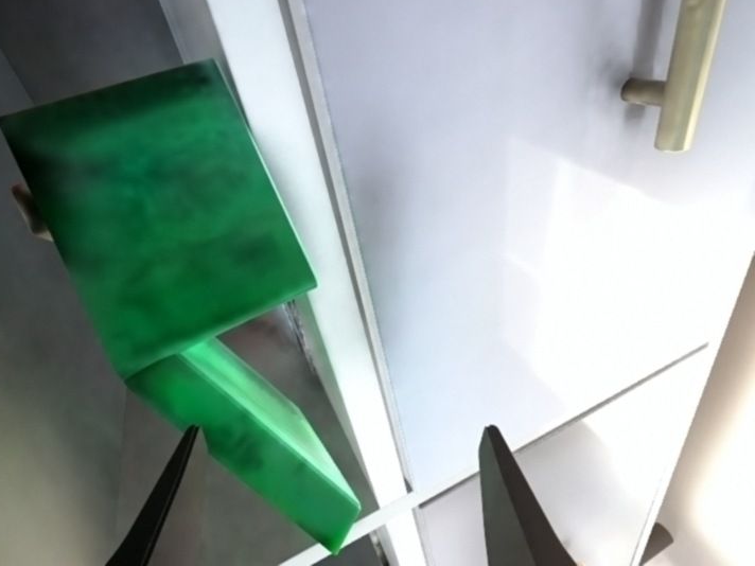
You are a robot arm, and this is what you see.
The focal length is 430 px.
**What is the remaining forward travel for the fingers to reach the green open box at <120, 164> in millimeters?**
Close to 49 millimeters.

**How far is the spot at pixel <162, 324> from where the fingertips are in millimeters?**
59 millimeters from the fingertips.

**How far should the hand move laterally to line up with the green open box at <120, 164> in millimeters?**
Maybe 64 millimeters left.

**The spot at pixel <89, 176> is to the right of the end effector, true?**
no

**Tool tip moves 30 millimeters along its heading. Still short of the spot at pixel <72, 523> afterwards?**
yes

**Lateral shift needed to align the end effector with the spot at pixel <72, 523> in millimeters?**
Probably 160 millimeters left.

